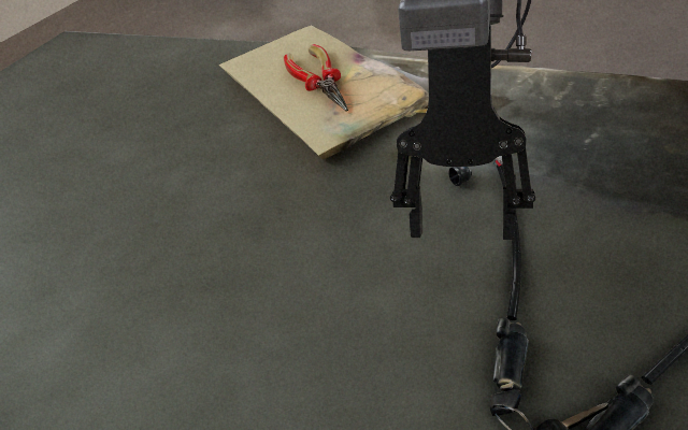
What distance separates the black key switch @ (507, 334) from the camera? Around 427 millimetres
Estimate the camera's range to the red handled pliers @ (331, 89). Around 726 millimetres
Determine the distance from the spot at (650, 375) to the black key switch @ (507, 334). Around 92 millimetres
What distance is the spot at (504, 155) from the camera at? Around 424 millimetres
